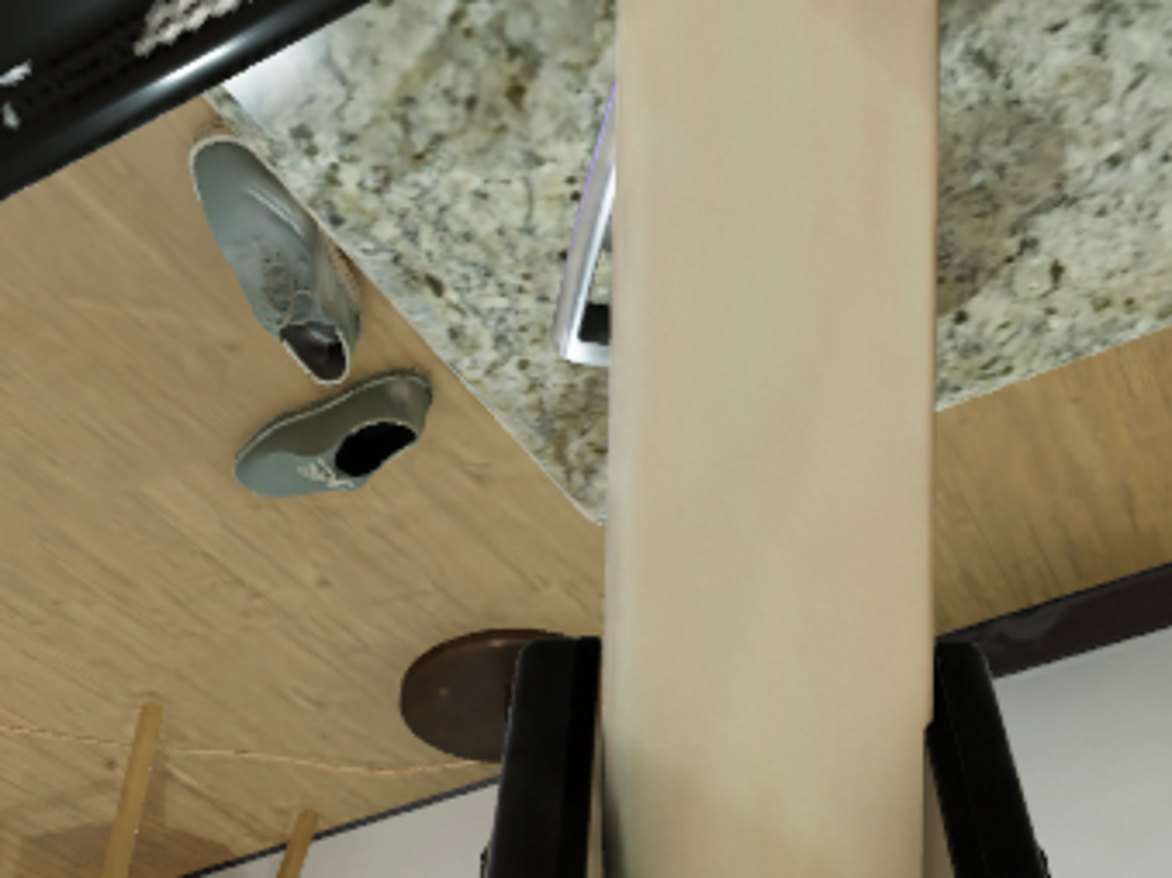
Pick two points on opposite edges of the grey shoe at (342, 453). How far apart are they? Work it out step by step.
True span: about 12.2 cm
Edge pixels: (318, 397), (357, 486)
Span in the image = sqrt((357 - 318)^2 + (486 - 397)^2) = 97 px
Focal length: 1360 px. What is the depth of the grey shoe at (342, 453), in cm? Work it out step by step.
Depth = focal length * true span / span in the image = 1360 * 12.2 / 97 = 171.1 cm
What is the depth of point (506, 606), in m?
2.07
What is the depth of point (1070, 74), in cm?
43.6
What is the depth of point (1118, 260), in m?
0.50
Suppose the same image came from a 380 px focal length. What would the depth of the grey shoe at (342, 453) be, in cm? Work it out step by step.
Depth = focal length * true span / span in the image = 380 * 12.2 / 97 = 47.8 cm
